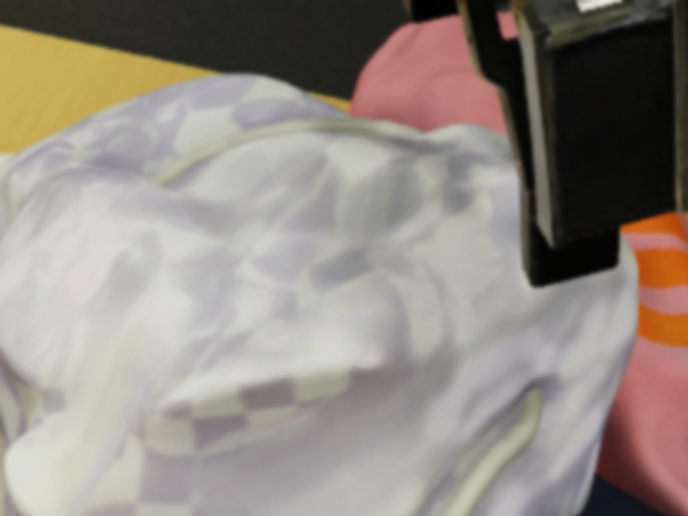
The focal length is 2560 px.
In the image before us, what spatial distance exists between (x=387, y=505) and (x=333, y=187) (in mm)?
82

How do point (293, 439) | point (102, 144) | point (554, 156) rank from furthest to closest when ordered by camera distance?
point (102, 144) > point (293, 439) > point (554, 156)

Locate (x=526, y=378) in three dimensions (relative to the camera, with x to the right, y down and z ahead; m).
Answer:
(0.046, 0.030, 0.646)

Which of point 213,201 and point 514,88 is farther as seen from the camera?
point 213,201

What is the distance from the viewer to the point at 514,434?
2.115 ft

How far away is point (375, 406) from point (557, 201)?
4.27 inches

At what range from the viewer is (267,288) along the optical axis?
638 millimetres

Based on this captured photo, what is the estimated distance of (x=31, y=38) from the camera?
88.7 cm

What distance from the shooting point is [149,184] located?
2.164ft

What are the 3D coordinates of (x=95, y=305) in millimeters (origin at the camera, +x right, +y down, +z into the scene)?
(-62, 12, 637)

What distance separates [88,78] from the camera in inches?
34.34

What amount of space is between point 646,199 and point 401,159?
0.125 metres

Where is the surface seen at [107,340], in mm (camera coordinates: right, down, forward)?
(-59, 20, 635)

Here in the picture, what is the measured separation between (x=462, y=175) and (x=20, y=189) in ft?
0.391

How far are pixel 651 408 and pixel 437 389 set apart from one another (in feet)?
0.337

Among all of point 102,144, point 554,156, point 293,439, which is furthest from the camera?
point 102,144

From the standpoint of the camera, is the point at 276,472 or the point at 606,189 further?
the point at 276,472

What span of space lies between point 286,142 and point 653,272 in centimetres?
12.8

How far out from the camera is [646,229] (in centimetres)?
73.7

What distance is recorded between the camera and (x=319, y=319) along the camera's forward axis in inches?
24.48

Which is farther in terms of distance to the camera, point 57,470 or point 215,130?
point 215,130

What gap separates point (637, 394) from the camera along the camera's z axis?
71.0 centimetres

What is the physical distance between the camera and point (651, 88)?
519 millimetres
